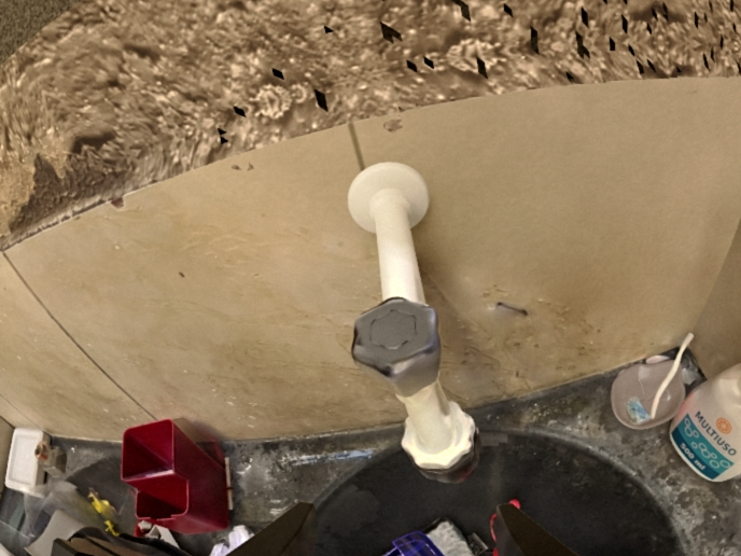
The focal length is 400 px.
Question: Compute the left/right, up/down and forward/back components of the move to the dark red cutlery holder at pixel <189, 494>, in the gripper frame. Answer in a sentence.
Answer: You'd move 23.7 centimeters to the left, 19.8 centimeters down and 21.8 centimeters forward.

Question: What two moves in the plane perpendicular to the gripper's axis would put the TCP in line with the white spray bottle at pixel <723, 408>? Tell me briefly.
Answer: It's 28.8 centimeters to the right and 8.2 centimeters down.

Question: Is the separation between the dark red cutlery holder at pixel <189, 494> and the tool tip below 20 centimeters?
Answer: no

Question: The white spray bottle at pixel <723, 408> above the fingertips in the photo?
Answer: Yes.

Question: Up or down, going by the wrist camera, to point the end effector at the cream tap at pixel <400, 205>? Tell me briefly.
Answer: In the picture, up.

